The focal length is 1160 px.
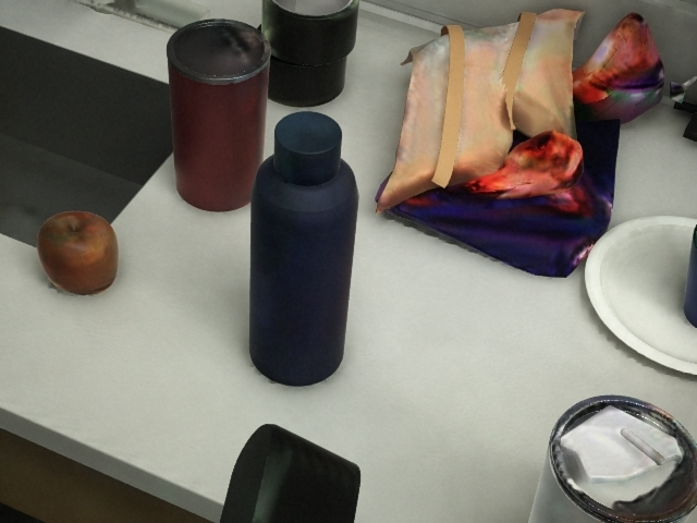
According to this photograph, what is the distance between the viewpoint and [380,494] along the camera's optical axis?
818mm

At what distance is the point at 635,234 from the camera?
1.008m

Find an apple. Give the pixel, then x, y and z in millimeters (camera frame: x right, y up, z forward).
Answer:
(74,243), at (-211, 14, 893)

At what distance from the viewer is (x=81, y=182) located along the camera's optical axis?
4.070ft

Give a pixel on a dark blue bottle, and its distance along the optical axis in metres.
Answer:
(317,290), 0.803 metres

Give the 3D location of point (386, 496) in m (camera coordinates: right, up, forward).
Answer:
(0.026, -0.165, 0.817)

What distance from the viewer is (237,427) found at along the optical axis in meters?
0.849

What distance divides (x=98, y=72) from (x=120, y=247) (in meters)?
0.266

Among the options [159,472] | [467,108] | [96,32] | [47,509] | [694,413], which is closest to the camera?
[159,472]

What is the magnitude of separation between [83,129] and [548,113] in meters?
0.490

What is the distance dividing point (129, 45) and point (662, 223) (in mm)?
550

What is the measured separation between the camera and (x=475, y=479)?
0.832 meters

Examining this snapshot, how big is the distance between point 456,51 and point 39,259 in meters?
0.424

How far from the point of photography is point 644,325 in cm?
94.6

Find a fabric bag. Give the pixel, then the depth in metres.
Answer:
(444, 138), 1.018 metres

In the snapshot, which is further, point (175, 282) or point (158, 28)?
point (158, 28)

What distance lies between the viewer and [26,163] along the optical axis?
1.255m

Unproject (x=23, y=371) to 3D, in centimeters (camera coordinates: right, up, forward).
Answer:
(-24.4, -8.2, 87.2)

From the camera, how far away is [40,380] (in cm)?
86.6

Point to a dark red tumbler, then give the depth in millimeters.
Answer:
[205, 128], 936 millimeters

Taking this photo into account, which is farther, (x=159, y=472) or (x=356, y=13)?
(x=356, y=13)
